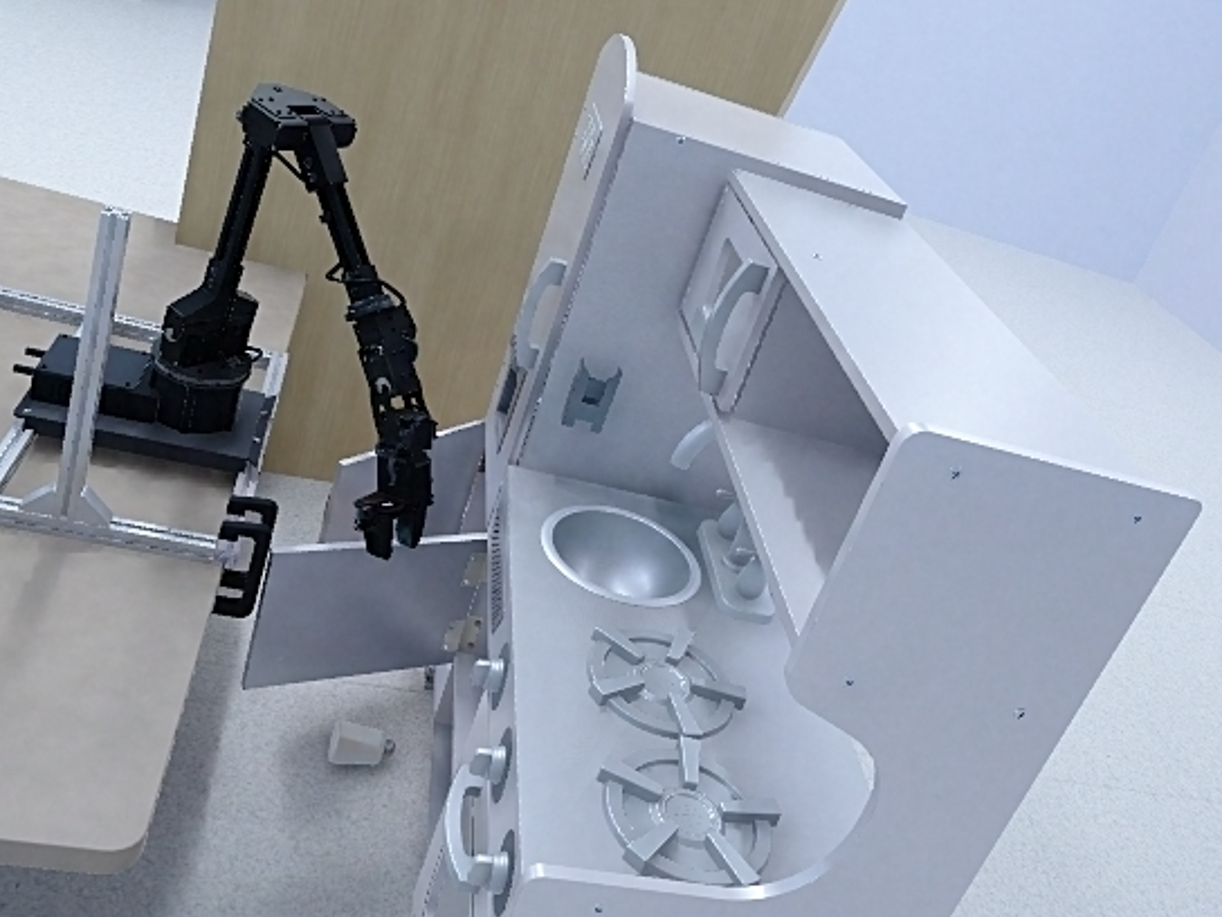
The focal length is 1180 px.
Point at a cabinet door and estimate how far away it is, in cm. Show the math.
Position in the image: (326, 614)
Edges: (256, 618), (471, 604)
Apparent size = √((471 − 256)² + (618 − 604)²) = 215 px
Real size ≈ 23.3 cm
Distance = focal length × real size / apparent size = 1180 × 23.3 / 215 = 127.9 cm
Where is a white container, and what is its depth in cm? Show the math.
Position in the image: (356, 749)
Edges: (330, 742), (395, 742)
Apparent size = 395 − 330 = 65 px
Real size ≈ 7.9 cm
Distance = focal length × real size / apparent size = 1180 × 7.9 / 65 = 143.4 cm
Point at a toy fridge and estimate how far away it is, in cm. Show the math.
Position in the image: (537, 313)
Edges: (485, 501), (630, 38)
Apparent size = √((630 − 485)² + (501 − 38)²) = 485 px
Real size ≈ 53.1 cm
Distance = focal length × real size / apparent size = 1180 × 53.1 / 485 = 129.2 cm
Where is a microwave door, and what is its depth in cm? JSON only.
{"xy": [733, 300], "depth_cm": 96.3}
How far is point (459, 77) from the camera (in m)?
1.700
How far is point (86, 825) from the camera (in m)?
0.828
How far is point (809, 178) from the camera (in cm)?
114.4
